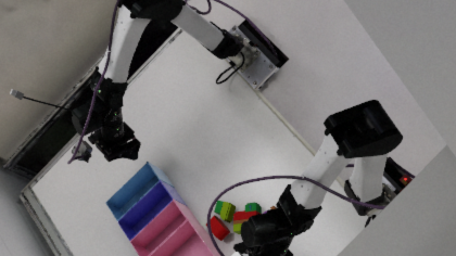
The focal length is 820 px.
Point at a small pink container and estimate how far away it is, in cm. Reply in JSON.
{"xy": [159, 226], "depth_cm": 219.0}
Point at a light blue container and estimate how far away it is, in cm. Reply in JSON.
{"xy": [147, 178], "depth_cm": 227.0}
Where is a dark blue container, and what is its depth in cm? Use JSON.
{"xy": [159, 195], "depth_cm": 222.5}
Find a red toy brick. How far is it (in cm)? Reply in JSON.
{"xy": [215, 224], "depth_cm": 209.5}
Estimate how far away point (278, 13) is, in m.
2.249
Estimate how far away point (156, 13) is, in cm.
187.2
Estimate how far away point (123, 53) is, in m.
1.917
